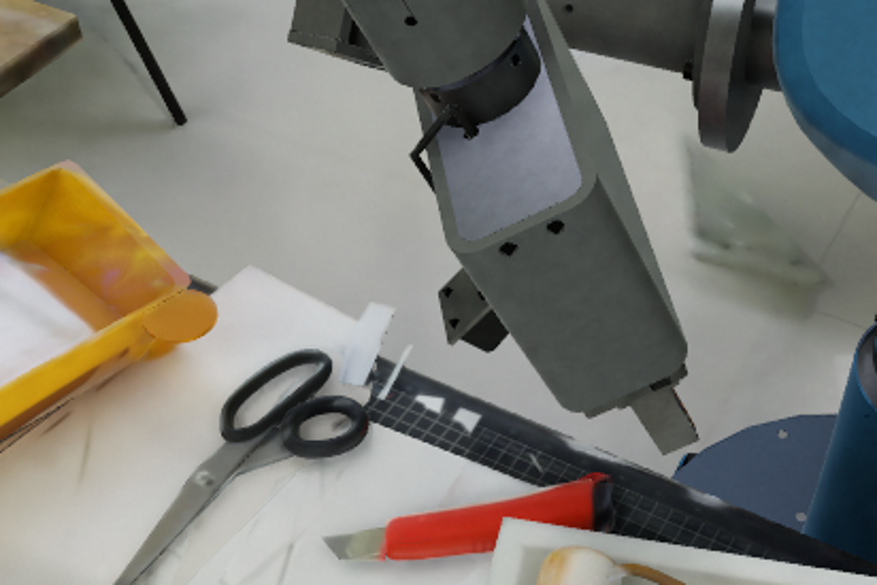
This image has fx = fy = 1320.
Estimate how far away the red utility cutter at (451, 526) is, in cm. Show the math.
Physical size ≈ 16.4 cm
Opposite edges: (330, 547), (614, 500)
Size in the image = sqrt((614 - 330)^2 + (547 - 500)^2) = 288 px
Distance from the camera = focal length * physical size / size in the image = 1320 * 16.4 / 288 = 75.2 cm
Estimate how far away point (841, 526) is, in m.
1.160
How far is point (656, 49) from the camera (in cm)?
71.8
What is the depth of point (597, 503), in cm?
75.3
